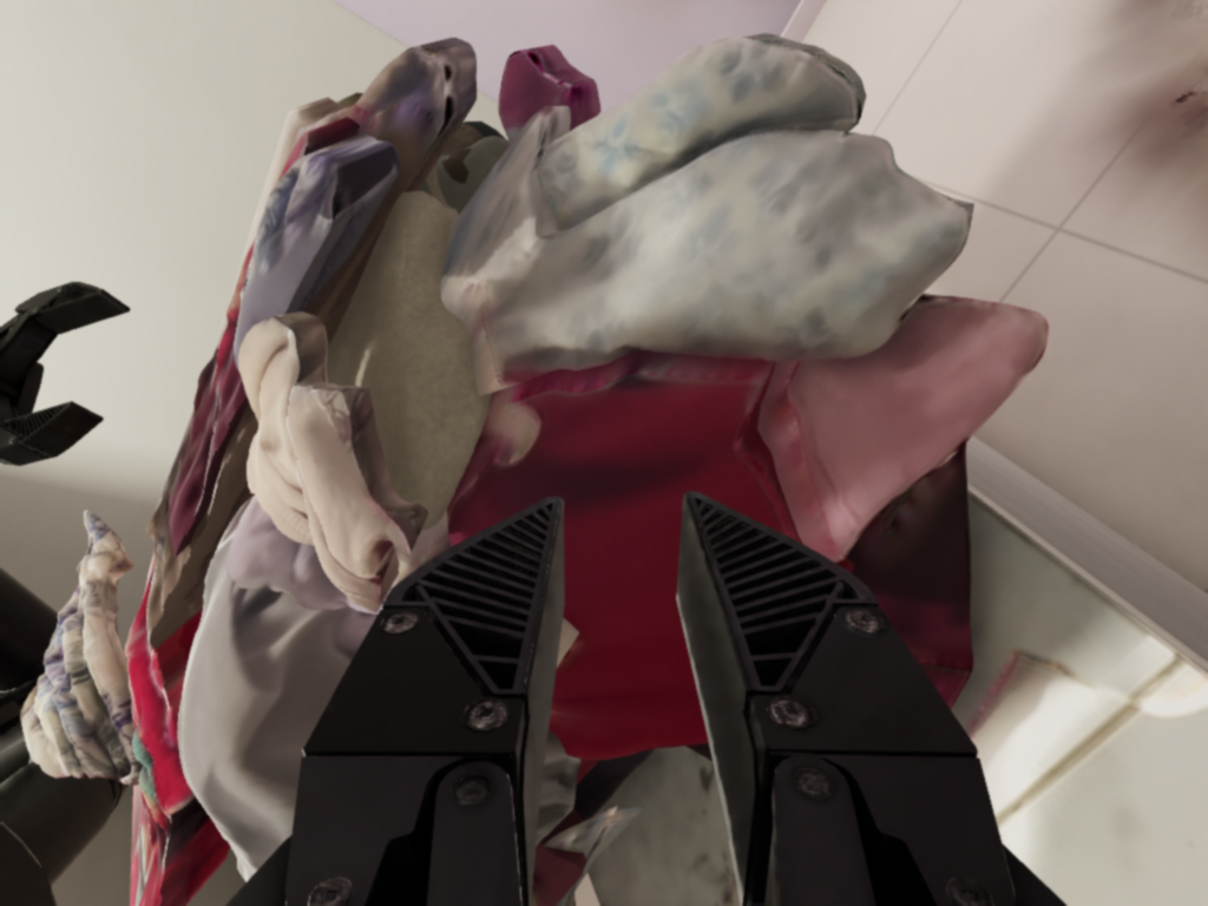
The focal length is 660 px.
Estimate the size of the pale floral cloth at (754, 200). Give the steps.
Actual size ≈ 20.2 cm
Opposite edges: (450, 231), (926, 184)
Size in pixels = √((926 - 450)² + (231 - 184)²) = 478 px
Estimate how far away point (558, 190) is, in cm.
29.1
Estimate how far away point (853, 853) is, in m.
0.062
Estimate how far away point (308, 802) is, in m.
0.067
